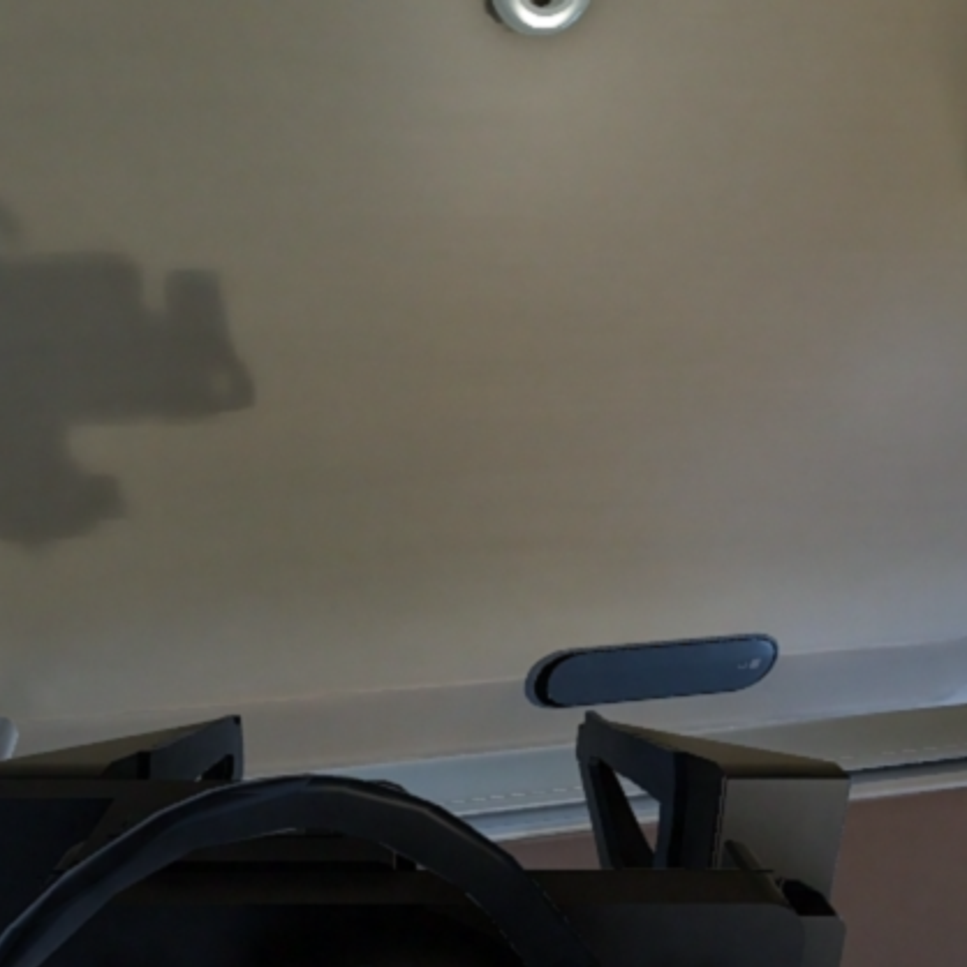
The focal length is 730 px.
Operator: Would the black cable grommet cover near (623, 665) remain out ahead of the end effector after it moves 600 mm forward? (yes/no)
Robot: no
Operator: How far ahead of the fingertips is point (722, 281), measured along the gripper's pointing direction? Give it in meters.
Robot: around 0.252 m
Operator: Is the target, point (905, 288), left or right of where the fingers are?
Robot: right
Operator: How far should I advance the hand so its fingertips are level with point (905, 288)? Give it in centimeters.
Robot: around 27.2 cm
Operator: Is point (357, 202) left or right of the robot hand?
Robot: left
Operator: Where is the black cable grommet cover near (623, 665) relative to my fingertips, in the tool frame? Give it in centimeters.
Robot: right by 16.8 cm, down by 13.6 cm, forward by 35.5 cm
